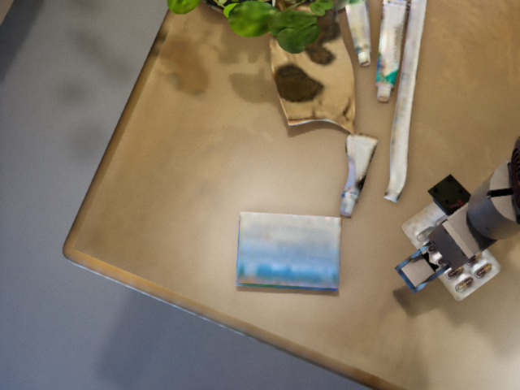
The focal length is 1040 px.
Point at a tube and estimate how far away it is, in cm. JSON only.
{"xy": [358, 23], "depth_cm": 112.5}
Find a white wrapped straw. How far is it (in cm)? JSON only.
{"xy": [413, 32], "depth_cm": 112.7}
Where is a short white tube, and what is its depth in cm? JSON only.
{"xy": [361, 149], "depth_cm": 110.8}
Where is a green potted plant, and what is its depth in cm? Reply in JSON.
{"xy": [266, 15], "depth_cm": 94.0}
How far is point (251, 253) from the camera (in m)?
1.063
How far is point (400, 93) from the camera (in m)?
1.116
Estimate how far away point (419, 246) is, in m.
1.088
